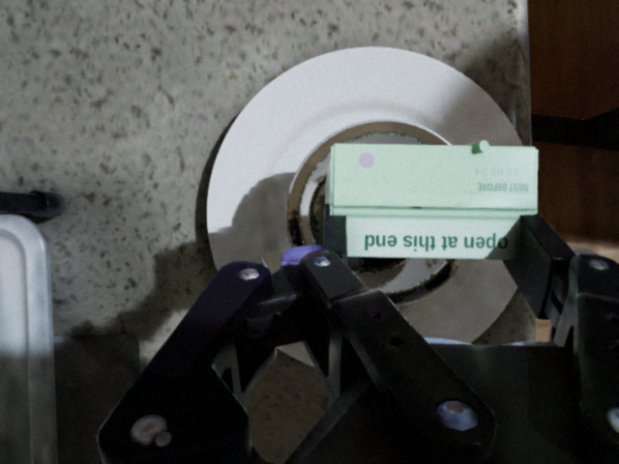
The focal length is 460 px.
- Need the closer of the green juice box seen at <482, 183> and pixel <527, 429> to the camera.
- pixel <527, 429>
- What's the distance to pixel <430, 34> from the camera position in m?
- about 0.329 m
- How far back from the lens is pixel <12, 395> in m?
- about 0.299 m
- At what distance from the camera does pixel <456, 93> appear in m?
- about 0.310 m
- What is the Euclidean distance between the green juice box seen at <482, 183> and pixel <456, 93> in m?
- about 0.184 m
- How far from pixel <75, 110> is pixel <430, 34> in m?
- about 0.262 m
